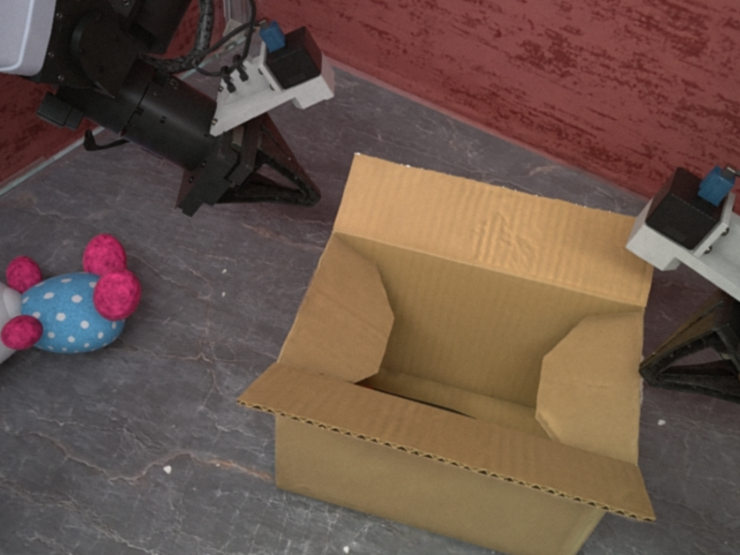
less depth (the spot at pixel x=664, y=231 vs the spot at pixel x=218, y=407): the spot at pixel x=664, y=231
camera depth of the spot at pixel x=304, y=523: 0.584 meters
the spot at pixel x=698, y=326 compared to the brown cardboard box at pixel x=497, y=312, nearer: the spot at pixel x=698, y=326
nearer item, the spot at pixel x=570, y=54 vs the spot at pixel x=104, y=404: the spot at pixel x=104, y=404
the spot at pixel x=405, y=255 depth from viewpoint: 0.567 meters
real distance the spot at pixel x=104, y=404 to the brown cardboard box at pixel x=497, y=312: 0.329 meters
